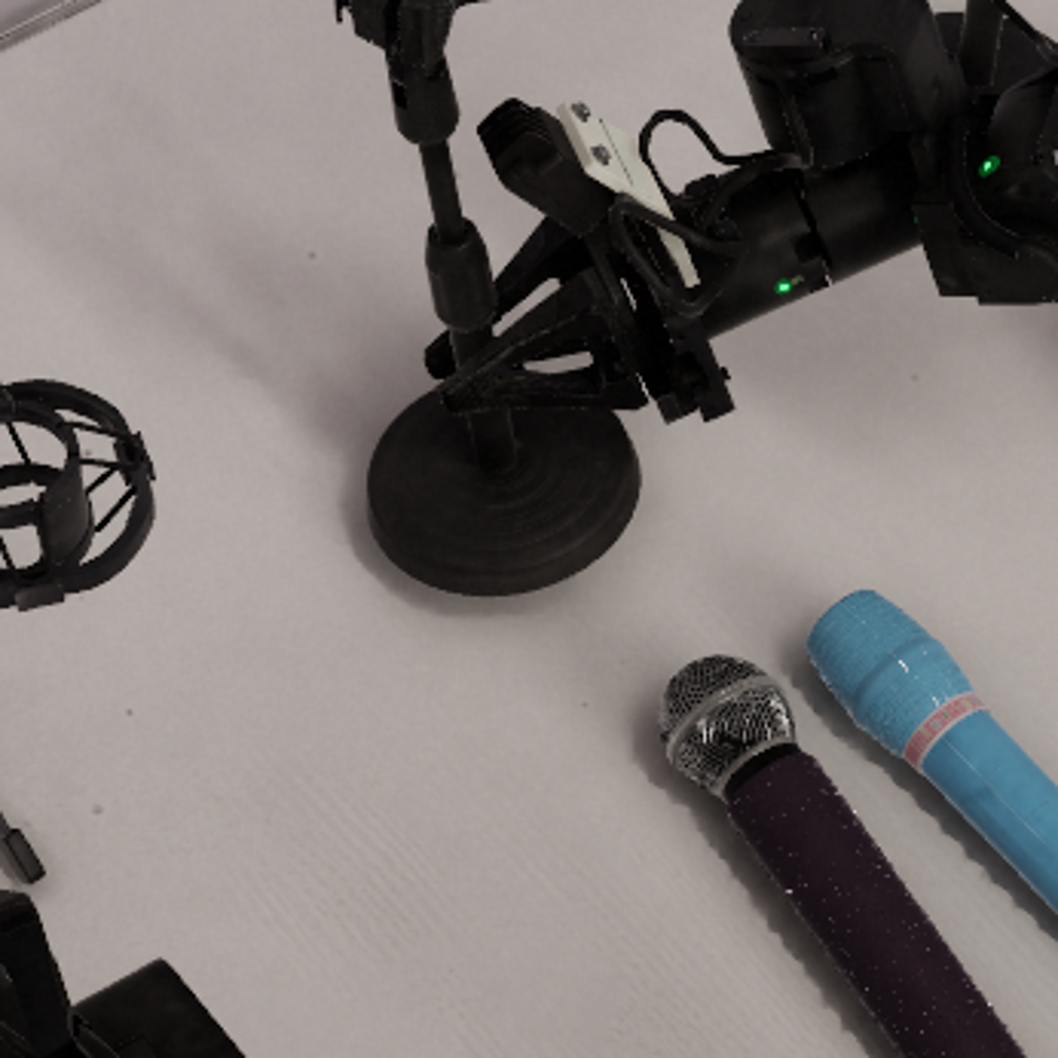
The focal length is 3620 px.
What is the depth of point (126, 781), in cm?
141.3
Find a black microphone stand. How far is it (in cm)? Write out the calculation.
Position in the image: (463, 478)
Edges: (367, 482), (632, 514)
Apparent size = sqrt((632 - 367)^2 + (514 - 482)^2) = 267 px
True size: about 10.8 cm
Distance = focal length * true size / apparent size = 3620 * 10.8 / 267 = 146.4 cm
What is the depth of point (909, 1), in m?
1.333
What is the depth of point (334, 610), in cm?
146.2
